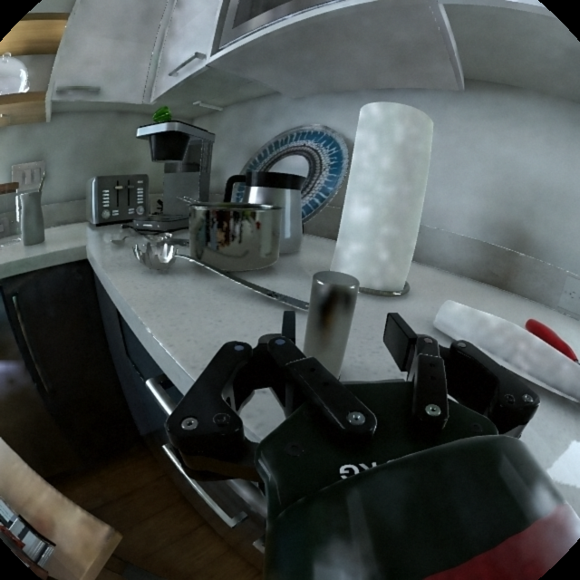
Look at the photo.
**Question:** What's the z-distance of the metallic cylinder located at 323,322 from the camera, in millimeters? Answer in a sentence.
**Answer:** The camera depth at the metallic cylinder located at 323,322 is 165 millimetres.

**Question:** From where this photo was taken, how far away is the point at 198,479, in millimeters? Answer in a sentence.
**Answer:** Seen from the camera, the point at 198,479 lies at a depth of 70 millimetres.

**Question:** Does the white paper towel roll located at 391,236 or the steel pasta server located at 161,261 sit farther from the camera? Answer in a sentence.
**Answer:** Between the steel pasta server located at 161,261 and the white paper towel roll located at 391,236, the one that lies farther from the camera is the steel pasta server.

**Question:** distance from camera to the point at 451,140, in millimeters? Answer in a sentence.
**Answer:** The point at 451,140 is at a depth of 510 millimetres.

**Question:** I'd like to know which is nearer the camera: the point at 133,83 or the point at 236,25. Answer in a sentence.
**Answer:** When the point at 133,83 and the point at 236,25 are compared by distance to the camera, the closer is the point at 236,25.

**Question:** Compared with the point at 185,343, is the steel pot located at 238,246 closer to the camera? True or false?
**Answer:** false

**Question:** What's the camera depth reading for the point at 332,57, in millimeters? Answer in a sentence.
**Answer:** The point at 332,57 lies at roughly 449 millimetres from the camera.

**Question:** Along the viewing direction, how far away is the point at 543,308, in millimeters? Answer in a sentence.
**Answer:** Relative to the camera, the point at 543,308 sits at a depth of 410 millimetres.

